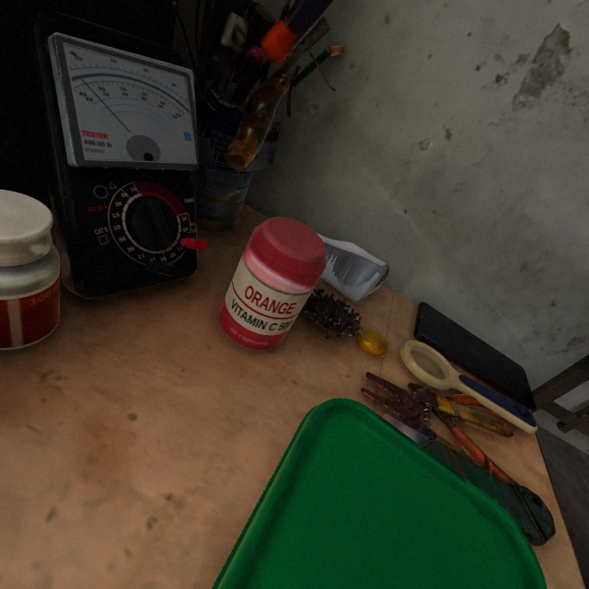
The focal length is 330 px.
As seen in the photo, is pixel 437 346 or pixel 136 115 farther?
pixel 437 346

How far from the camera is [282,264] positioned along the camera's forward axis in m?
0.226

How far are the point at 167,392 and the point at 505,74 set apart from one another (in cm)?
43.0

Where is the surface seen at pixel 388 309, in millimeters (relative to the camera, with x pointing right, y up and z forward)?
(120, -19, 425)

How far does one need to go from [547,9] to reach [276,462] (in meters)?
0.453

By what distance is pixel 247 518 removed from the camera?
189 millimetres

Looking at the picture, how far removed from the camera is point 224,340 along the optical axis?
276mm

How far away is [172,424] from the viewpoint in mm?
209

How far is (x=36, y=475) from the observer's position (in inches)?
6.46

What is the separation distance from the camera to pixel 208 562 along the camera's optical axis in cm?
16.7

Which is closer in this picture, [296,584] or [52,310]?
[296,584]

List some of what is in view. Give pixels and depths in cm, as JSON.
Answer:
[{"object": "wire stripper", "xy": [409, 412], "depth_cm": 29.5}, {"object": "black analog multimeter", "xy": [103, 125], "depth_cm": 21.4}]

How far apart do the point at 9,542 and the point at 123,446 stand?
56mm

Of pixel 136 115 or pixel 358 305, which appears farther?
pixel 358 305

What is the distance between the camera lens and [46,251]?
0.590ft

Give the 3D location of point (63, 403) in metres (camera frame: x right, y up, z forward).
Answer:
(-0.133, -0.062, 0.192)

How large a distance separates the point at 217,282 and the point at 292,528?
232 mm

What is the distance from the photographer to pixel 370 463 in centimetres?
16.8
